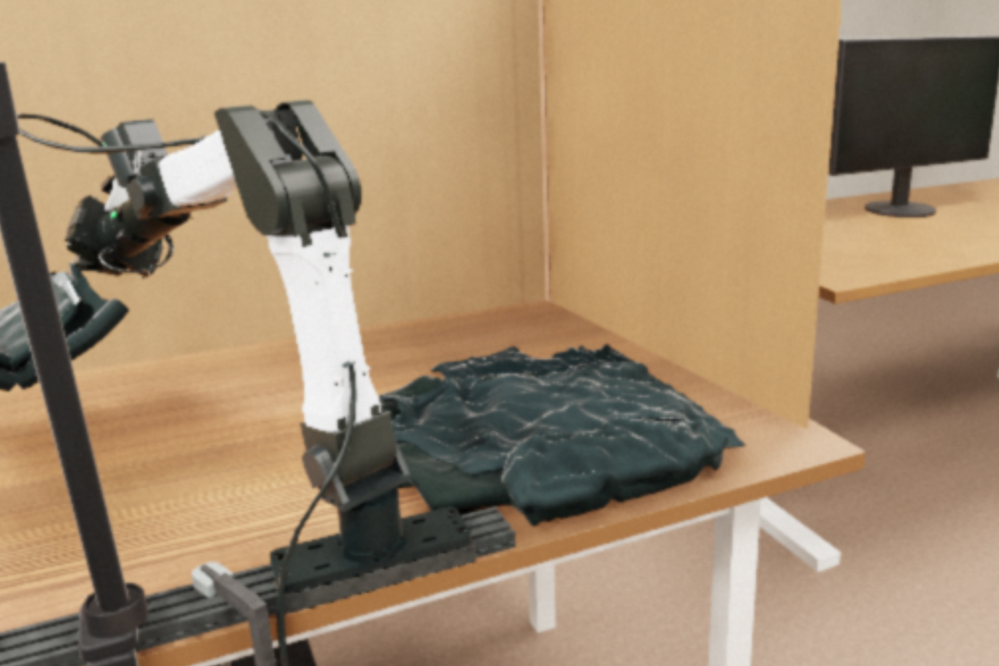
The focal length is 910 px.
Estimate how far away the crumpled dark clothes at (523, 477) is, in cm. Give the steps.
Real size ≈ 37.8 cm
Edges: (417, 490), (722, 454)
Size in the image = √((722 - 417)² + (490 - 454)²) = 307 px
Distance = focal length × real size / size in the image = 910 × 37.8 / 307 = 112.0 cm
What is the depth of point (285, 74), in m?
1.506
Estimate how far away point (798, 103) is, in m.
1.187
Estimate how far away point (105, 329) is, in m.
1.103
